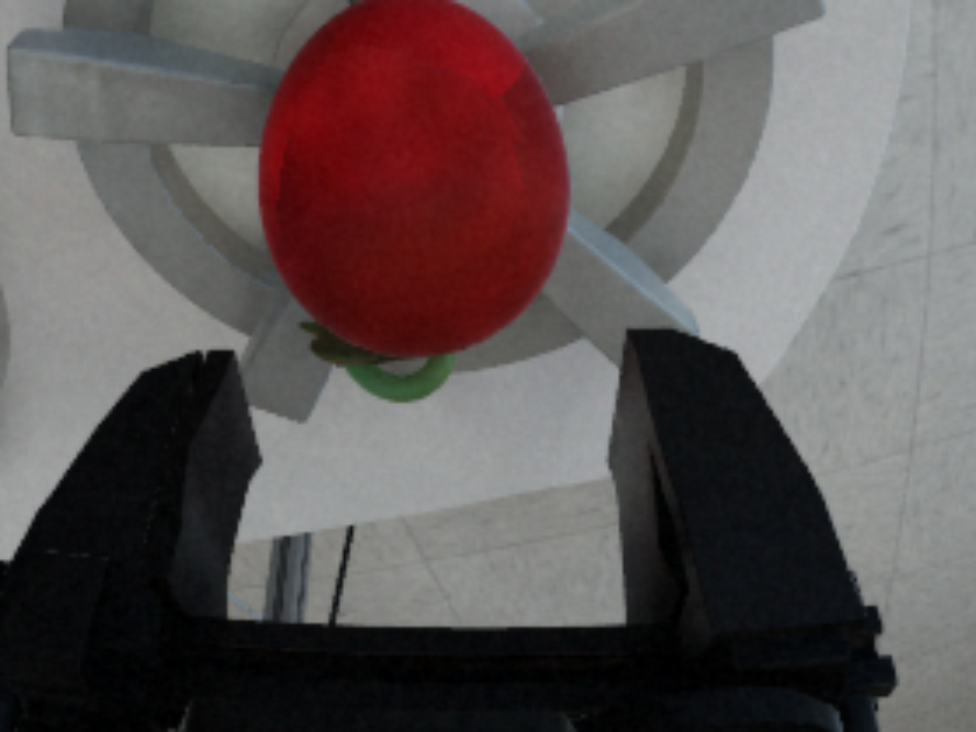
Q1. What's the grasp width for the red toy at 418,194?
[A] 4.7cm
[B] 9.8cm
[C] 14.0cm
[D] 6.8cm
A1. [A]

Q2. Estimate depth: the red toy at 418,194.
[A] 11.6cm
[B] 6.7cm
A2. [A]

